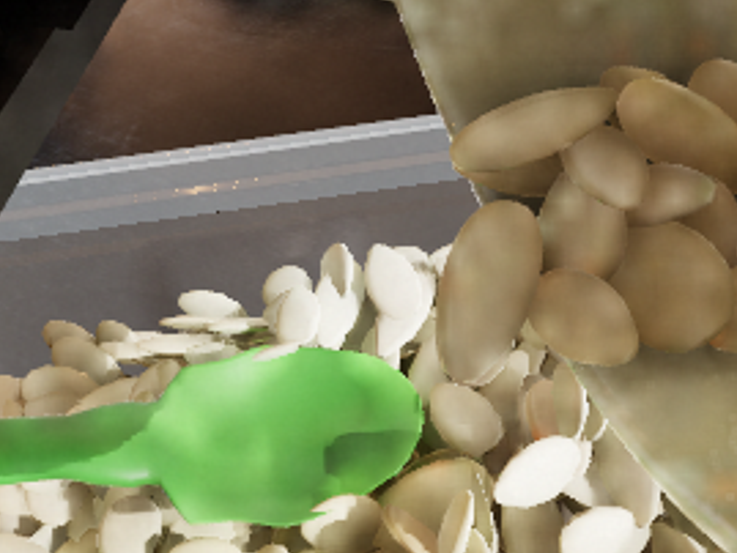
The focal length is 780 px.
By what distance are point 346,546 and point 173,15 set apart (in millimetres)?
309

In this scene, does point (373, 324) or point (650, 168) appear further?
point (373, 324)

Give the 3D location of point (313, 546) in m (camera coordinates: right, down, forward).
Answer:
(-0.009, 0.043, 0.131)

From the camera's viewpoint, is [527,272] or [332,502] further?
[332,502]

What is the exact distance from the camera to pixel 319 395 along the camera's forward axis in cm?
15.1

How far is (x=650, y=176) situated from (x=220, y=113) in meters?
0.237

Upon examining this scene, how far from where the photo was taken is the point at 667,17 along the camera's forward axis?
10.1 centimetres

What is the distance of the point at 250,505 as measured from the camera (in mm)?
132

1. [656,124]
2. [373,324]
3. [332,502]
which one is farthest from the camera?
[373,324]

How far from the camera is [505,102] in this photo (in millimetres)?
108

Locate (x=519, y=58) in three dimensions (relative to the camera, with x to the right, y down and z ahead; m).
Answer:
(0.021, -0.031, 0.108)

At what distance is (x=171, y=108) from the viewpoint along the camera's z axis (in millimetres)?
311

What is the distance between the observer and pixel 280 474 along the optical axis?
5.52 inches

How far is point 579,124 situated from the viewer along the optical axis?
0.096 meters

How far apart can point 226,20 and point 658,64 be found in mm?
296

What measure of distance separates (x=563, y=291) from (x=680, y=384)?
0.66 inches

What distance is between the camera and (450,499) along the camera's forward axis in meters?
0.126
